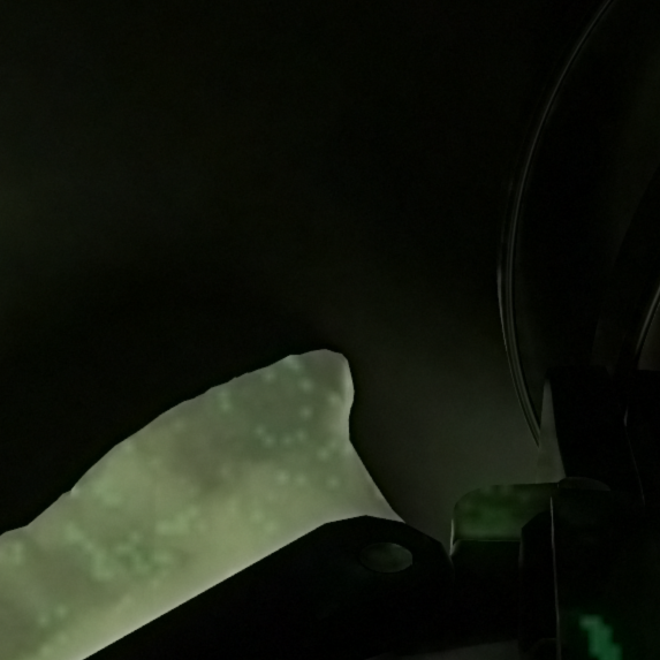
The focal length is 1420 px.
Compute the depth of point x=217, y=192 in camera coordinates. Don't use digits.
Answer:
Three hundred ten millimetres
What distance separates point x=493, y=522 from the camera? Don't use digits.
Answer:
One hundred forty-one millimetres
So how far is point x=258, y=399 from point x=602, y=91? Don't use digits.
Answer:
Ninety-eight millimetres
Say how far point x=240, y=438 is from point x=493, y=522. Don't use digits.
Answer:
One hundred forty millimetres
